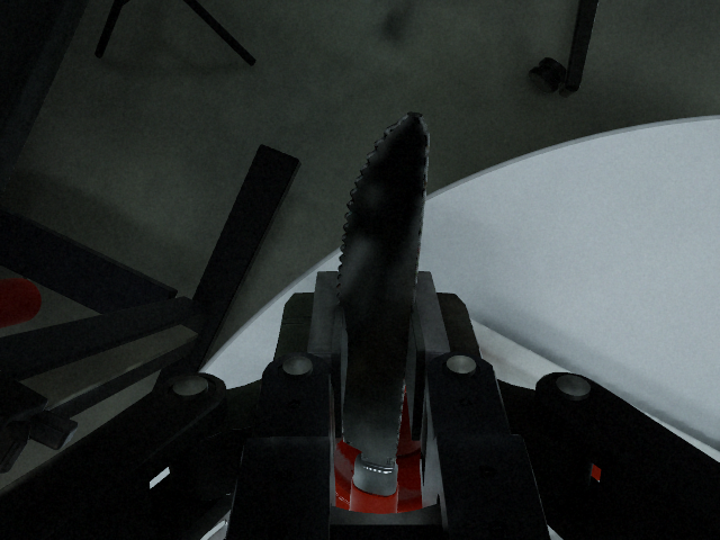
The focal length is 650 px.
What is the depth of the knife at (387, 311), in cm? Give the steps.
Actual span: about 1.5 cm
Edge pixels: (343, 308), (411, 314)
Apparent span = sqrt((411 - 343)^2 + (314 - 308)^2) = 68 px
Depth = focal length * actual span / apparent span = 650 * 1.5 / 68 = 14.3 cm
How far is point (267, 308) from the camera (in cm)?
39.3
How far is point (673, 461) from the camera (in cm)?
9.5
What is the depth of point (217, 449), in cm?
10.8
